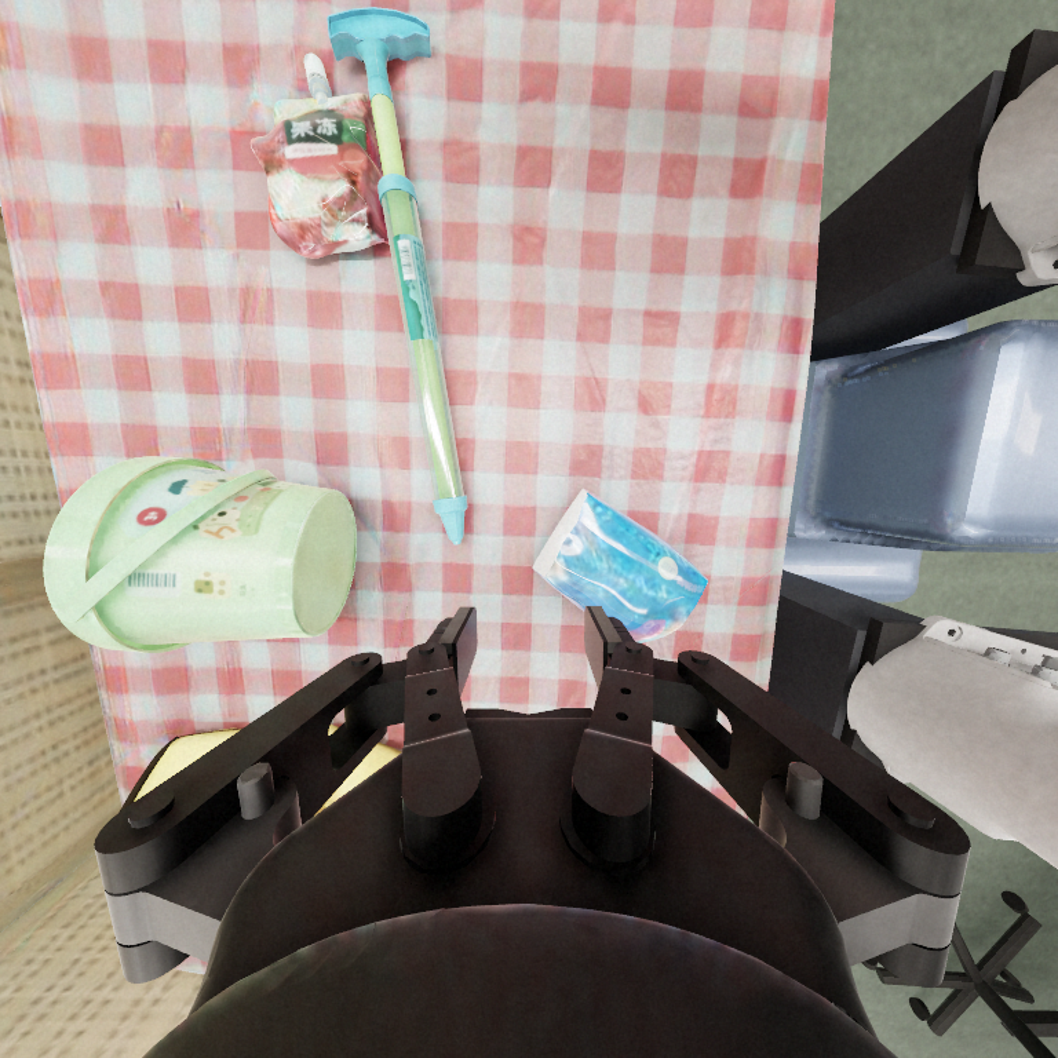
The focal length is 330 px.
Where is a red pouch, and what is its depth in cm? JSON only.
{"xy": [340, 174], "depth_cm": 25.6}
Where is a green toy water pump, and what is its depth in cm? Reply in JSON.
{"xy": [397, 37], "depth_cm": 25.7}
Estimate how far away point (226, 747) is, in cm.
6.8
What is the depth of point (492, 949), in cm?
2.0
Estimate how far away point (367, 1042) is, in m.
0.017
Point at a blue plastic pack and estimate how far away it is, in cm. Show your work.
Location: (584, 559)
Edges: (555, 530), (687, 617)
Apparent size = √((687 - 555)² + (617 - 530)²) = 158 px
Real size ≈ 13.4 cm
Depth = focal length · real size / apparent size = 330 · 13.4 / 158 = 28.0 cm
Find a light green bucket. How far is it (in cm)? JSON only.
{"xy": [108, 546], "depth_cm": 19.5}
